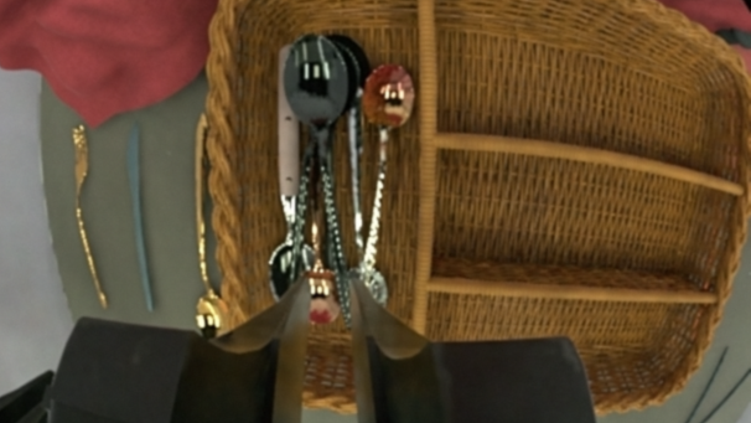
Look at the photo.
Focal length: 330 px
1. what is distance of point (79, 191) to the camera
26.0 cm
2. The silver spoon @ (357, 185) sits on which side of the fingers, left or right?
Right
3. How far are you from the gold spoon @ (211, 320)? Measure from the fingertips.
19.7 cm
4. What's the camera's distance to the gold fork @ (81, 165)?
25.7 cm
5. For alignment with the metallic spoon @ (390, 104), what lateral step should the arm take?
3.6 cm right
6. Please say distance from gripper finger tip until the black spoon @ (319, 104).
11.4 cm
